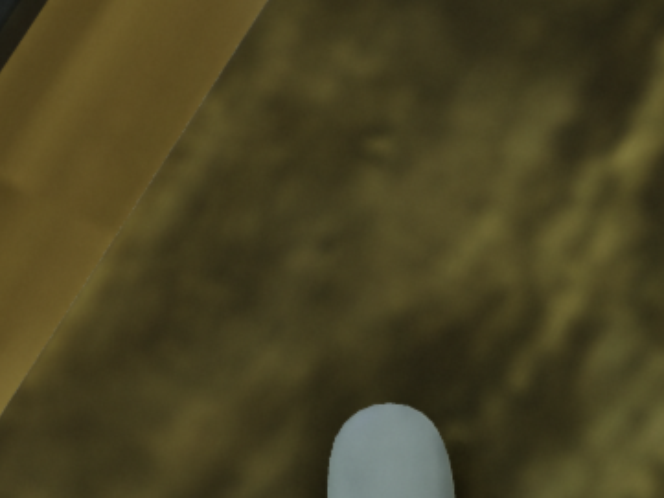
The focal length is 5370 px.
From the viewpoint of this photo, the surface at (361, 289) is 0.7 meters away.
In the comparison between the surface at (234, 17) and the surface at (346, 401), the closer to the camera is the surface at (346, 401).
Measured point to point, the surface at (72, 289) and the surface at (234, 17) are 0.1 meters apart.
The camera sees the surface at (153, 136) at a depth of 1.6 meters.
